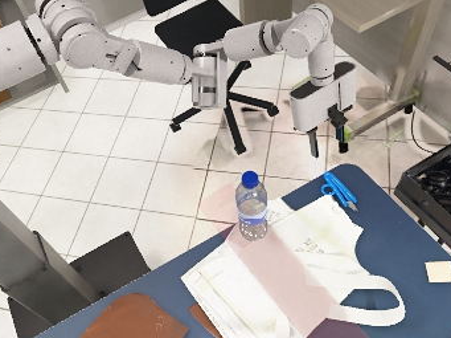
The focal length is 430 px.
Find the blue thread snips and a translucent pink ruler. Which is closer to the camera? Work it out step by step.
Blue thread snips: at (329, 179), depth ≈ 101.3 cm
Translucent pink ruler: at (326, 328), depth ≈ 82.9 cm
Depths: 82.9 < 101.3
Closer to the camera: translucent pink ruler
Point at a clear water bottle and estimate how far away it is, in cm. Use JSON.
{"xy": [249, 202], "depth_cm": 81.7}
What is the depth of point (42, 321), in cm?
168.2
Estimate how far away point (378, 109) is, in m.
2.247
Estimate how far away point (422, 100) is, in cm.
227.1
